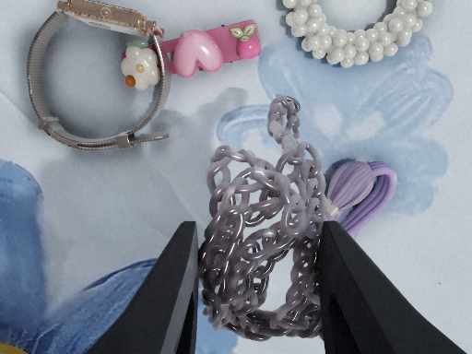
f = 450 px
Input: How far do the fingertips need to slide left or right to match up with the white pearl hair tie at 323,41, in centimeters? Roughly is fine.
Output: 3 cm right
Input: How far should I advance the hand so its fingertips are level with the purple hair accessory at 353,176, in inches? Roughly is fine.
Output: 3 in
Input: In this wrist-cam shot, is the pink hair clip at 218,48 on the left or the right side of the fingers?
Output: left
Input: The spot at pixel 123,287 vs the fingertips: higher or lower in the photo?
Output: lower
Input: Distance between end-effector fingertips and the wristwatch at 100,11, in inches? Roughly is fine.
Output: 5 in
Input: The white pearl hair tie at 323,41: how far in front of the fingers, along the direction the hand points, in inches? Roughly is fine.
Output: 4 in
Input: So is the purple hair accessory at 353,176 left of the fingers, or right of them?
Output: right
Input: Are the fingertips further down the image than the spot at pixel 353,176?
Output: yes
